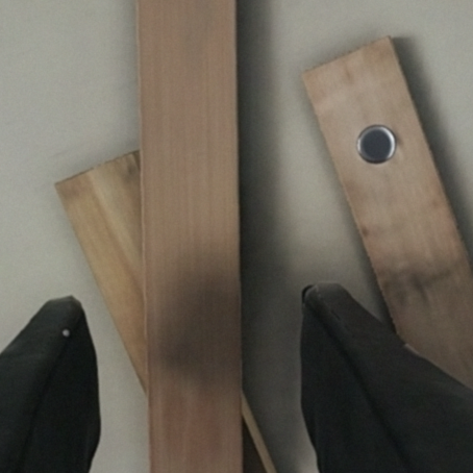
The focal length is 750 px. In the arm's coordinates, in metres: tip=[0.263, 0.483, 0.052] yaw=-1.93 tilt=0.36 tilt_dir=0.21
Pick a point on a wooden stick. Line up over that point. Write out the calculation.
Wooden stick: at (191, 324)
Spot straight below the gripper: (214, 307)
Offset right in the image ≈ -0.004 m
Offset up in the image ≈ -0.003 m
Image right, in the arm's axes = (cos(yaw), sin(yaw)) = (cos(-1.93), sin(-1.93)) = (-0.352, -0.936)
Image up, in the arm's axes = (-sin(yaw), cos(yaw)) = (0.936, -0.352)
Move = offset right × image right + offset up × image up = -0.004 × (-0.352, -0.936) + (-0.003) × (0.936, -0.352) = (-0.001, 0.005) m
Goal = tip + move = (0.263, 0.483) + (-0.001, 0.005) = (0.262, 0.488) m
Length of the move = √((-0.001)² + 0.005²) = 0.005 m
Already lined up (within 0.02 m)? 0.005 < 0.02, so yes
